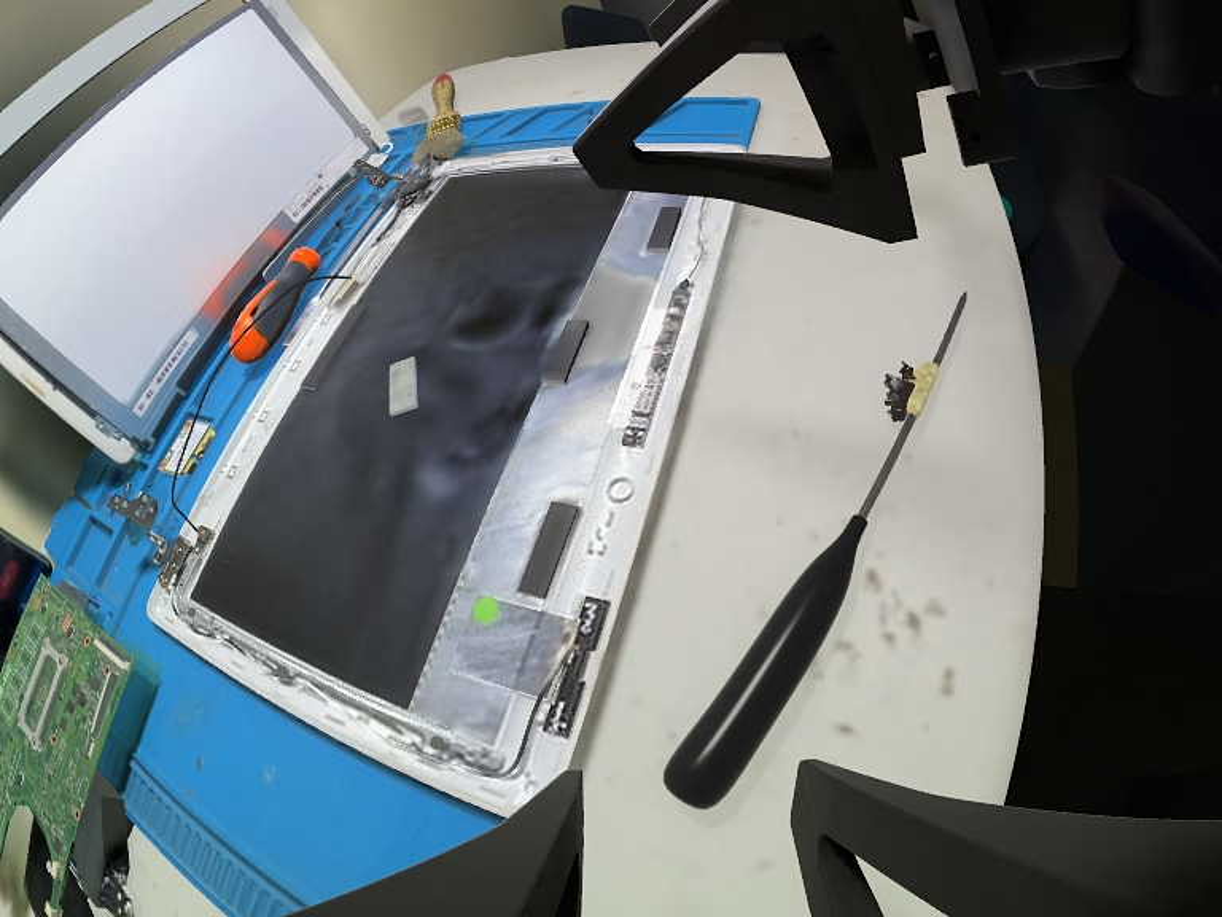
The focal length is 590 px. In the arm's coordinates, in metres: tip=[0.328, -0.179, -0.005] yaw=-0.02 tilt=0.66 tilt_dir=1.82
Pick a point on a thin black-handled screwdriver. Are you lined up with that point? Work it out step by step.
Thin black-handled screwdriver: at (700, 766)
Going straight down, the gripper lands at: (704, 795)
Gap right in the image ≈ 0.000 m
Gap up in the image ≈ 0.007 m
Image right, in the arm's axes = (cos(yaw), sin(yaw)) = (cos(-0.02), sin(-0.02)) = (1.000, -0.020)
Image up, in the arm's axes = (-sin(yaw), cos(yaw)) = (0.020, 1.000)
Move = gap right × image right + gap up × image up = 0.000 × (1.000, -0.020) + 0.007 × (0.020, 1.000) = (0.000, 0.007) m
Goal = tip + move = (0.328, -0.179) + (0.000, 0.007) = (0.328, -0.172) m
Distance to move = √(0.000² + 0.007²) = 0.007 m
Lined up (within 0.02 m)? 0.007 < 0.02, so yes
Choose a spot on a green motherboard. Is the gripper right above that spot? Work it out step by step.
Green motherboard: at (66, 737)
Going straight down, the gripper lands at: (704, 795)
Gap right in the image ≈ -0.251 m
Gap up in the image ≈ -0.016 m (as if seen from straight overhead; perspective puts the point's pixel above the landing spot)
Image right, in the arm's axes = (cos(yaw), sin(yaw)) = (cos(-0.02), sin(-0.02)) = (1.000, -0.020)
Image up, in the arm's axes = (-sin(yaw), cos(yaw)) = (0.020, 1.000)
Move = gap right × image right + gap up × image up = -0.251 × (1.000, -0.020) + (-0.016) × (0.020, 1.000) = (-0.251, -0.011) m
Goal = tip + move = (0.328, -0.179) + (-0.251, -0.011) = (0.077, -0.190) m
Distance to move = √((-0.251)² + (-0.011)²) = 0.251 m
Lined up (within 0.02 m)? 0.251 ≥ 0.02, so no
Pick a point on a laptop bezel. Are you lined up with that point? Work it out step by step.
Laptop bezel: at (126, 37)
Going straight down, the gripper lands at: (704, 795)
Gap right in the image ≈ -0.281 m
Gap up in the image ≈ 0.320 m
Image right, in the arm's axes = (cos(yaw), sin(yaw)) = (cos(-0.02), sin(-0.02)) = (1.000, -0.020)
Image up, in the arm's axes = (-sin(yaw), cos(yaw)) = (0.020, 1.000)
Move = gap right × image right + gap up × image up = -0.281 × (1.000, -0.020) + 0.320 × (0.020, 1.000) = (-0.275, 0.326) m
Goal = tip + move = (0.328, -0.179) + (-0.275, 0.326) = (0.053, 0.147) m
Distance to move = √((-0.275)² + 0.326²) = 0.426 m
Lined up (within 0.02 m)? 0.426 ≥ 0.02, so no
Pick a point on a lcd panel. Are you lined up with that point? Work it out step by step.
Lcd panel: at (86, 284)
Going straight down, the gripper lands at: (704, 795)
Gap right in the image ≈ -0.288 m
Gap up in the image ≈ 0.193 m
Image right, in the arm's axes = (cos(yaw), sin(yaw)) = (cos(-0.02), sin(-0.02)) = (1.000, -0.020)
Image up, in the arm's axes = (-sin(yaw), cos(yaw)) = (0.020, 1.000)
Move = gap right × image right + gap up × image up = -0.288 × (1.000, -0.020) + 0.193 × (0.020, 1.000) = (-0.284, 0.199) m
Goal = tip + move = (0.328, -0.179) + (-0.284, 0.199) = (0.044, 0.020) m
Distance to move = √((-0.284)² + 0.199²) = 0.347 m
Lined up (within 0.02 m)? 0.347 ≥ 0.02, so no
